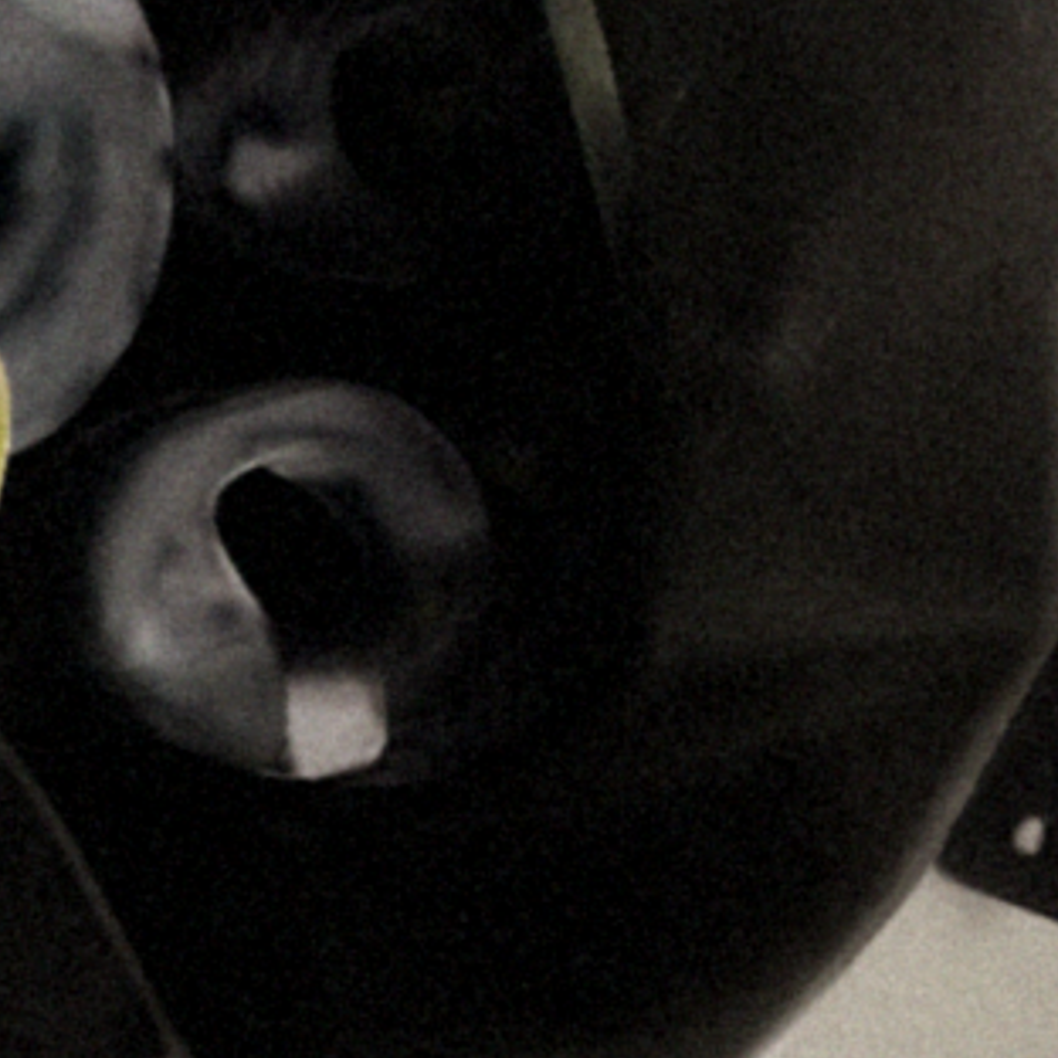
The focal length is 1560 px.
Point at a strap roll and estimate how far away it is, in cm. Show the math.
Location: (313, 700)
Opposite edges: (34, 576), (497, 576)
Apparent size = 497 - 34 = 463 px
Physical size ~ 9.4 cm
Distance from the camera = focal length * physical size / apparent size = 1560 * 9.4 / 463 = 31.7 cm
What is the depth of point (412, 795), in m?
0.289
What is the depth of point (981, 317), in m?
0.308
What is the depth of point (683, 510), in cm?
27.6
